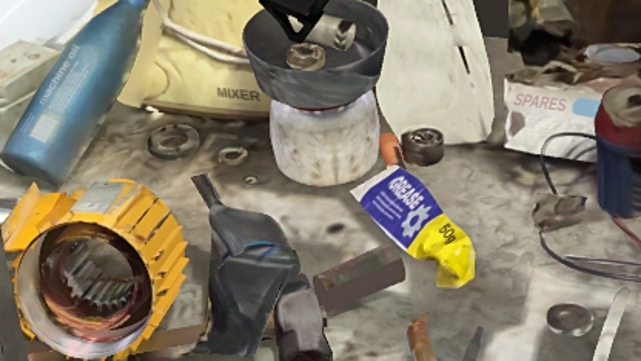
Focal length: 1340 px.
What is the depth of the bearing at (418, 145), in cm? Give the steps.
Real span ≈ 4.8 cm
Edges: (400, 145), (443, 145)
Span in pixels = 443 - 400 = 43 px
Depth = focal length × real span / span in pixels = 1340 × 4.8 / 43 = 149.6 cm
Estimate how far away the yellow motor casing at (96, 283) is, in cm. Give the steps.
Real span ≈ 16.1 cm
Edges: (92, 183), (99, 357)
Span in pixels = √((99 - 92)² + (357 - 183)²) = 174 px
Depth = focal length × real span / span in pixels = 1340 × 16.1 / 174 = 124.0 cm
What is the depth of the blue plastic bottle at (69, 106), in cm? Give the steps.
Real span ≈ 23.2 cm
Edges: (28, 175), (131, 3)
Span in pixels = √((131 - 28)² + (175 - 3)²) = 200 px
Depth = focal length × real span / span in pixels = 1340 × 23.2 / 200 = 155.4 cm
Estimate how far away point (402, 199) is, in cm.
143.1
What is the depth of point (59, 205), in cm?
127.4
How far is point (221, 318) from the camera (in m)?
1.244
